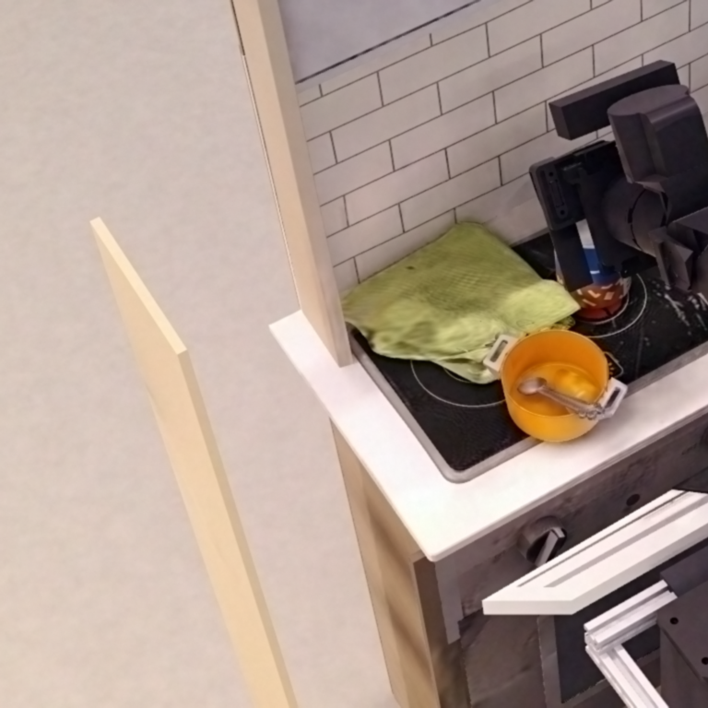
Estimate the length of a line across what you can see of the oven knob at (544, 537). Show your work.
Actual size ≈ 4.0 cm
Opposite edges: (523, 556), (561, 524)
Size in pixels = √((561 − 523)² + (556 − 524)²) = 50 px
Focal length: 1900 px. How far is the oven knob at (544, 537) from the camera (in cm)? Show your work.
Distance from the camera = focal length × actual size ÷ size in pixels = 1900 × 4.0 ÷ 50 = 152.0 cm
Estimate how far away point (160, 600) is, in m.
2.266
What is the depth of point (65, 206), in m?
2.698
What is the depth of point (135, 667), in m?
2.210
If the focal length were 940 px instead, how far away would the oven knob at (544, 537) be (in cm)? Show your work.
Distance from the camera = focal length × actual size ÷ size in pixels = 940 × 4.0 ÷ 50 = 75.2 cm
